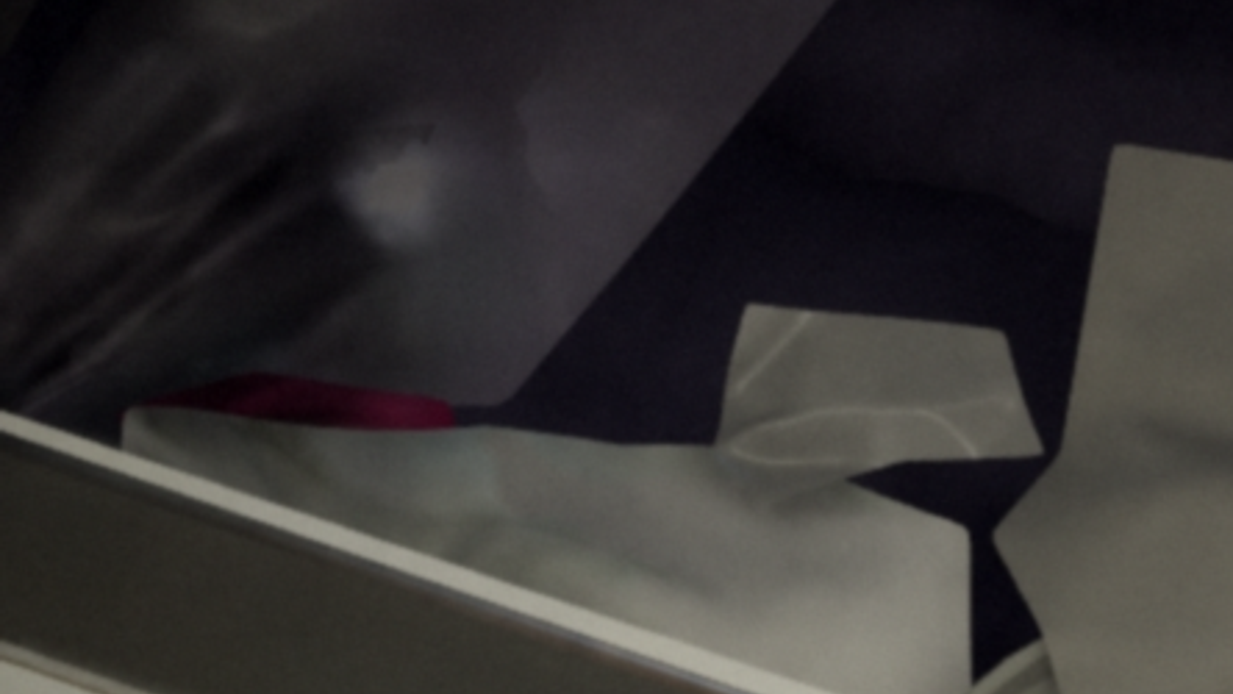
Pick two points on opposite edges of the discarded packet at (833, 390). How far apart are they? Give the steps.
True span ≈ 3.9 cm
Edge pixels: (722, 411), (1010, 358)
Span in pixels = √((1010 − 722)² + (411 − 358)²) = 293 px
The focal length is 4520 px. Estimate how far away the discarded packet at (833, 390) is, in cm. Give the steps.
Distance from the camera = focal length × true span / span in pixels = 4520 × 3.9 / 293 = 60.2 cm
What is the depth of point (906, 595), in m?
0.588
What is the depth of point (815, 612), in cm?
58.0
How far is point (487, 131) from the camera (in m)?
0.628
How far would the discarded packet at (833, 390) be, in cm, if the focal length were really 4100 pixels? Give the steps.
Distance from the camera = focal length × true span / span in pixels = 4100 × 3.9 / 293 = 54.6 cm
